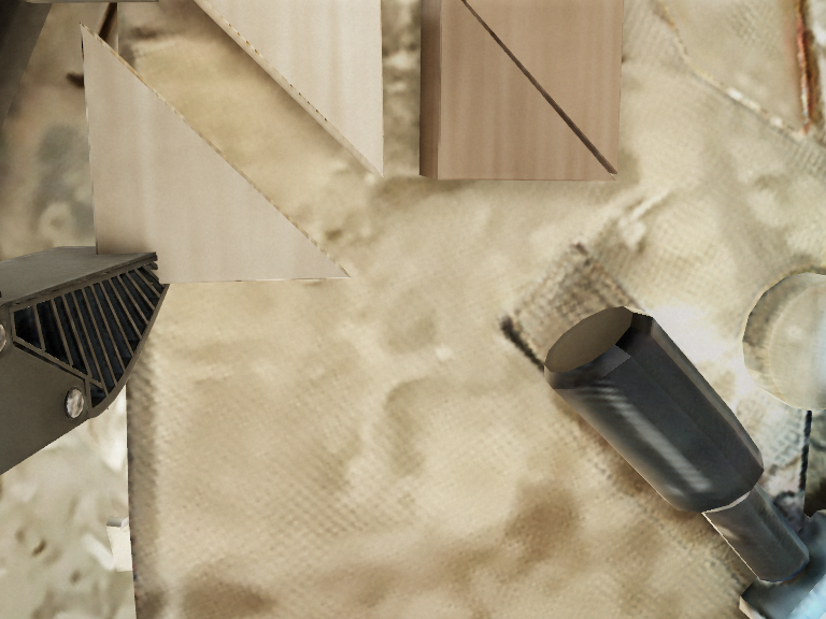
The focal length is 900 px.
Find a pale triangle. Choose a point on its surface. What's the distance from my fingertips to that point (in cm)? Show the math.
Where the fingertips would meet: pixel (121, 155), depth ≈ 19.0 cm
Pale triangle: pixel (211, 233), depth ≈ 18.1 cm
Forward = object depth - fingertip depth = 18.1 - 19.0 = -0.9 cm
Right of the fingertips ≈ 2.1 cm
Down from the fingertips ≈ 1.7 cm
Distance = sqrt(forward^2 + right^2 + down^2) = sqrt((-0.9)^2 + 2.1^2 + 1.7^2) = 2.8 cm
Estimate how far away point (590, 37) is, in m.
0.24
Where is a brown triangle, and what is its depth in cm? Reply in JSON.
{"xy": [464, 68], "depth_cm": 22.9}
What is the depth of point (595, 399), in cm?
22.5
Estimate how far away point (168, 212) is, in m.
0.18
